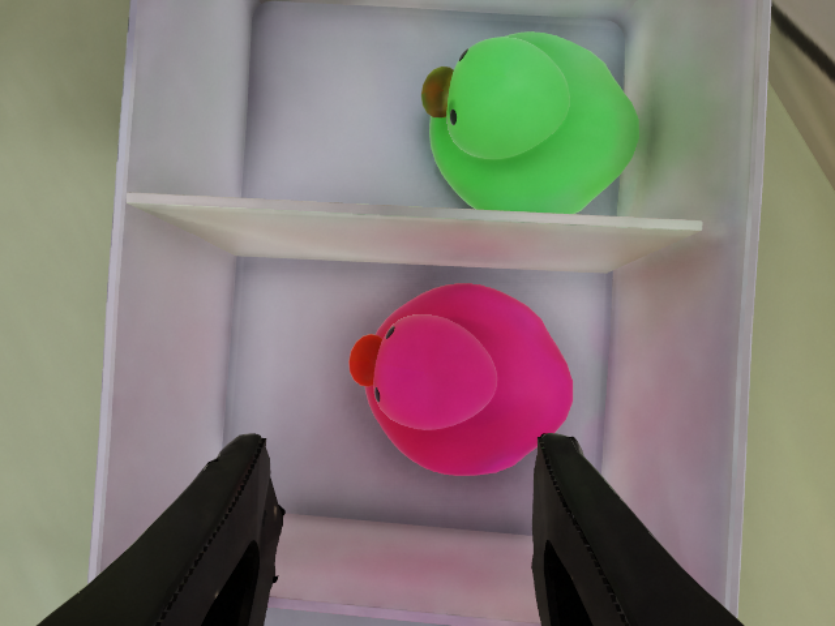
the pink rubber duck at (435,387) width estimate (cm) ... 4.8
point-to-point distance the pink rubber duck at (435,387)–the green rubber duck at (513,118) (cm) ... 6.0
